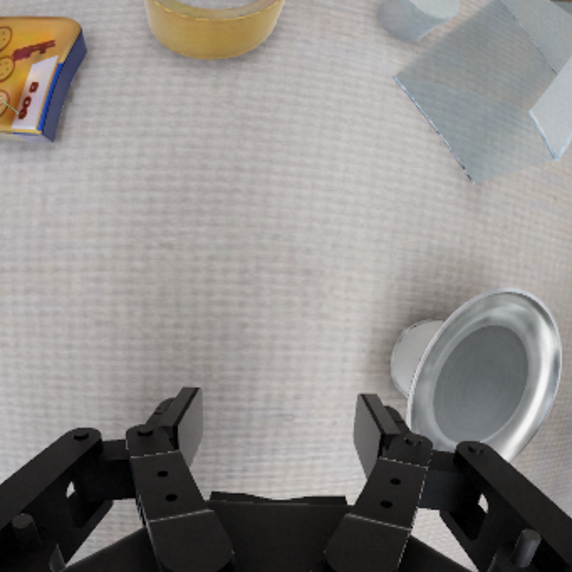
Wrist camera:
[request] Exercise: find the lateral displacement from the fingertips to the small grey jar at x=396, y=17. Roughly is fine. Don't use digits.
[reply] Right by nine centimetres.
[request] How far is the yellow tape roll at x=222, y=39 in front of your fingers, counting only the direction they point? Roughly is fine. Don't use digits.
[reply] Ten centimetres.
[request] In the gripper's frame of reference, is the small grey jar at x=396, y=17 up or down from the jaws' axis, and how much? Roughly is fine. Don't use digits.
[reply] Up by twenty-five centimetres.
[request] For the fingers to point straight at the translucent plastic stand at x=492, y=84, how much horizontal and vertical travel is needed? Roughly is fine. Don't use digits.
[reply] Right by fourteen centimetres, up by eighteen centimetres.
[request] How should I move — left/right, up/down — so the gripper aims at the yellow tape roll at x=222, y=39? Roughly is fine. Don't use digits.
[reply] Left by four centimetres, up by twenty centimetres.
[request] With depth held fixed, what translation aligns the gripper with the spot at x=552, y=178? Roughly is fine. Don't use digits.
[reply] Right by twenty-seven centimetres, up by fourteen centimetres.
